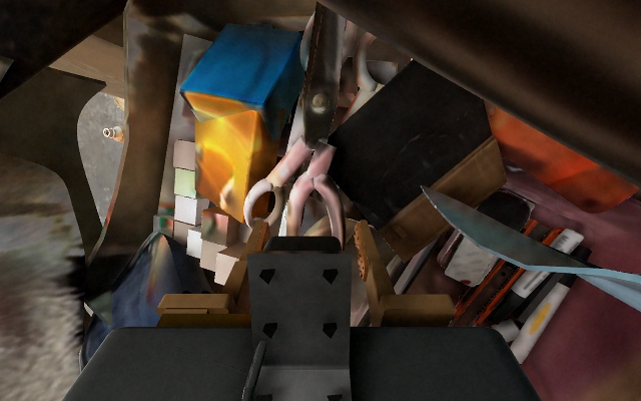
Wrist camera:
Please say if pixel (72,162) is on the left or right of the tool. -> left
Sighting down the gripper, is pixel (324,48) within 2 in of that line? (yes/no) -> no
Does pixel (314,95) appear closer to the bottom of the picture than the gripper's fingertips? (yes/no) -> no
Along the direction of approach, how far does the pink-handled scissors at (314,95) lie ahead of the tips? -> 1.4 in
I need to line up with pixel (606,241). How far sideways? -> 11.2 in right
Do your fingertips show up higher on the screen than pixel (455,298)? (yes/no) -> yes
